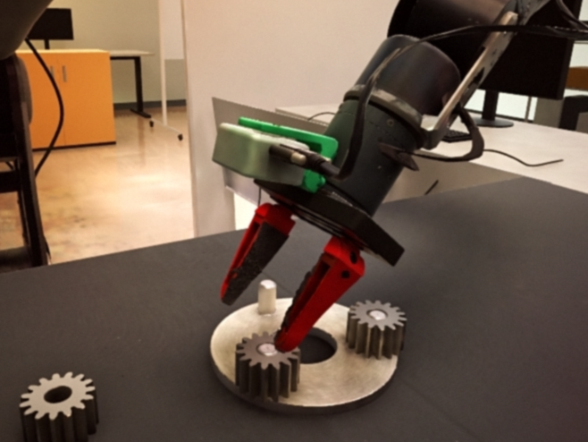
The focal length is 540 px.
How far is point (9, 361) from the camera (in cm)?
38.6
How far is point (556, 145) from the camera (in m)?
1.775
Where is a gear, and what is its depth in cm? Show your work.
Location: (277, 367)
Endpoints: (235, 366), (300, 366)
Size in the image = 300 − 235 = 65 px
Real size ≈ 4.2 cm
Depth = focal length × real size ÷ size in the image = 540 × 4.2 ÷ 65 = 34.9 cm
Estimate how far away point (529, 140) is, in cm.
183.7
